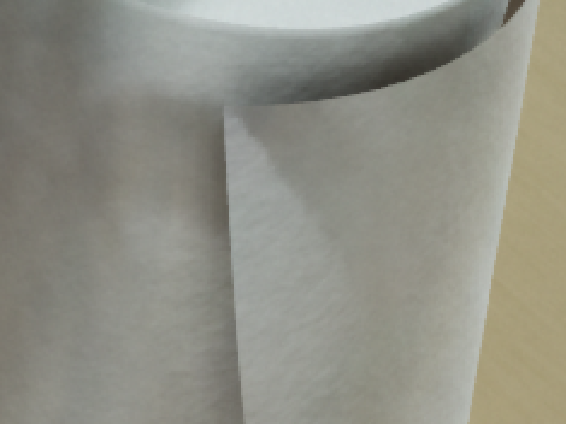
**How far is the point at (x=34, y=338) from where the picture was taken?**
The point at (x=34, y=338) lies at roughly 4.5 feet from the camera.

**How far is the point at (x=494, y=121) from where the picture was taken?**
The point at (x=494, y=121) lies at roughly 4.5 feet from the camera.

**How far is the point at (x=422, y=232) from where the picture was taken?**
The point at (x=422, y=232) lies at roughly 4.5 feet from the camera.

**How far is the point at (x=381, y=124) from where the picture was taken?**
The point at (x=381, y=124) lies at roughly 4.4 feet from the camera.

